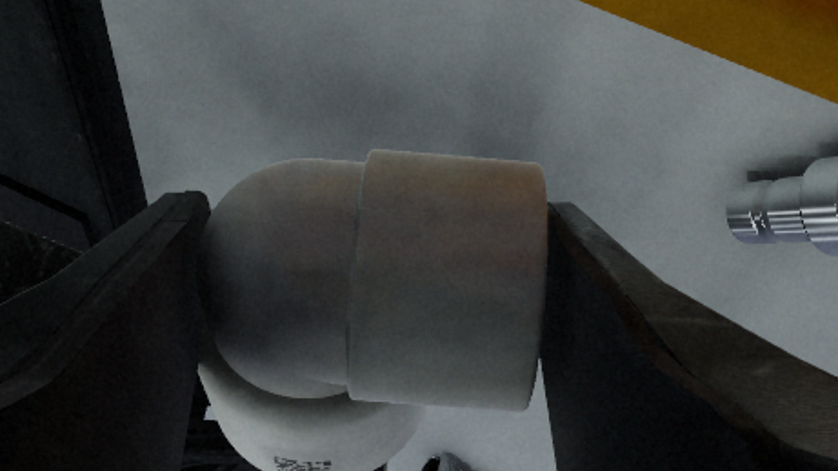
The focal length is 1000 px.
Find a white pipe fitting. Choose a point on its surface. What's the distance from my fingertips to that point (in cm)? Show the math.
Where the fingertips would meet: pixel (358, 189), depth ~ 13.9 cm
White pipe fitting: pixel (379, 320), depth ~ 11.9 cm
Forward = object depth - fingertip depth = 11.9 - 13.9 = -2.0 cm
Right of the fingertips ~ 0.3 cm
Down from the fingertips ~ 1.5 cm
Distance = sqrt(forward**2 + right**2 + down**2) = sqrt((-2.0)**2 + 0.3**2 + 1.5**2) = 2.5 cm
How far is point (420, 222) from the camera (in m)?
0.121
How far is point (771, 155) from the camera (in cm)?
24.7
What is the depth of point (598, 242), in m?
0.122
